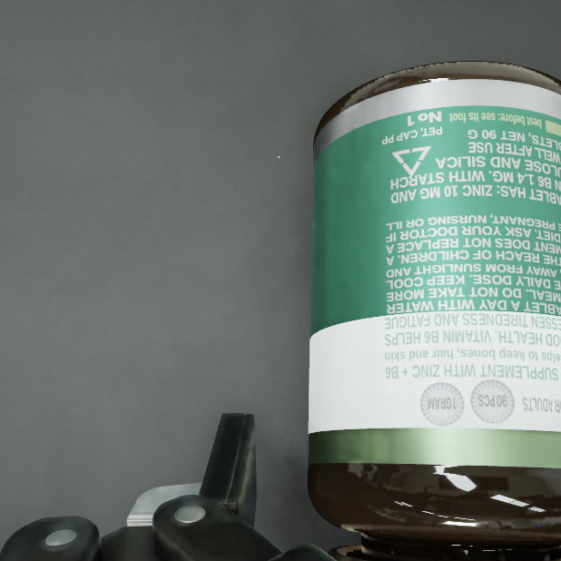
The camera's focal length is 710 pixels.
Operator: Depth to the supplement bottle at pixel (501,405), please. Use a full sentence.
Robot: The supplement bottle at pixel (501,405) lies at roughly 12.2 cm from the camera.
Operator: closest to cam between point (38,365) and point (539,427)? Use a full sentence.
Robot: In this photo, of point (38,365) and point (539,427), the one closer to the camera is point (539,427).
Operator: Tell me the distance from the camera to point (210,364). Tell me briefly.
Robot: The depth of point (210,364) is 18.9 cm.
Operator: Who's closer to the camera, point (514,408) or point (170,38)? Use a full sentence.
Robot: For point (514,408) versus point (170,38), closer to the camera is point (514,408).
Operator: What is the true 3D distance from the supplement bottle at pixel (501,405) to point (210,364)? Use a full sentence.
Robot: The supplement bottle at pixel (501,405) and point (210,364) sit about 8.8 cm from each other.
